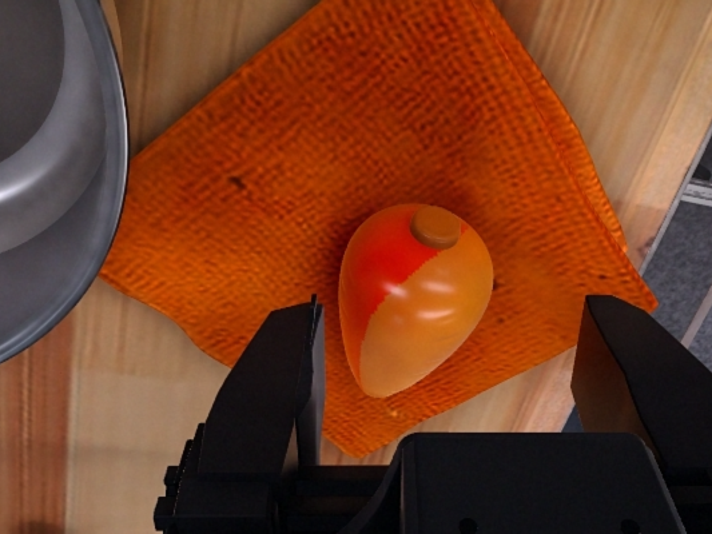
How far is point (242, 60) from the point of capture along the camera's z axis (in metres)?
0.17

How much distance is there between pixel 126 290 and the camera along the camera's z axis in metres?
0.18

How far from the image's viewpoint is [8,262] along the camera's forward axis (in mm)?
167

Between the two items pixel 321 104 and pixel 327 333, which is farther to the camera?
pixel 327 333

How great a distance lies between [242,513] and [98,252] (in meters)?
0.05

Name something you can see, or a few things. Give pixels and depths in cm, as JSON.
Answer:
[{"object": "orange carrot", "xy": [400, 291], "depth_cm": 15.2}]

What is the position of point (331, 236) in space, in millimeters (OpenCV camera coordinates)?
(-6, -7, 179)

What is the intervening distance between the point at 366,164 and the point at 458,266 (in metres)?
0.03

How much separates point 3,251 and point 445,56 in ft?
0.34

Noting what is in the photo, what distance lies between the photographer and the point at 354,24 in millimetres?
154

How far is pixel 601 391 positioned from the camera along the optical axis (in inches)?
5.50

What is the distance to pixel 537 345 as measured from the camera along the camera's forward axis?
19.2 centimetres

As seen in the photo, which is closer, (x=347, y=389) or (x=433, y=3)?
(x=433, y=3)

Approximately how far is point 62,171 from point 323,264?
6.2cm

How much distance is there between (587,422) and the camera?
14.9 centimetres

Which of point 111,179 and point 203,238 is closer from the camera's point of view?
point 111,179

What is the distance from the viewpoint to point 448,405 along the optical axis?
0.21 m

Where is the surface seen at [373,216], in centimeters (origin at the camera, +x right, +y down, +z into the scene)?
(0.4, -1.1, 16.4)
